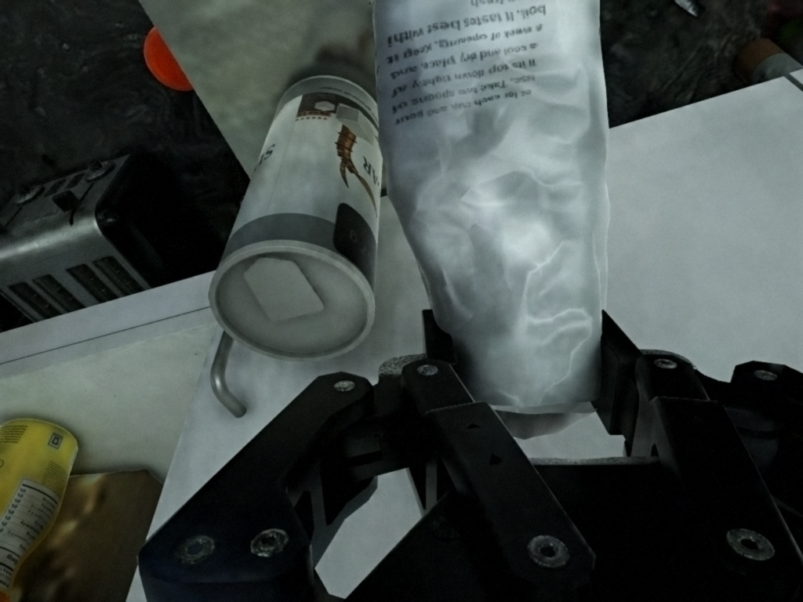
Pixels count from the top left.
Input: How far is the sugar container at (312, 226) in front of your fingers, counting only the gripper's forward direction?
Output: 86 mm
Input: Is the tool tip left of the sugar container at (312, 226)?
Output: no
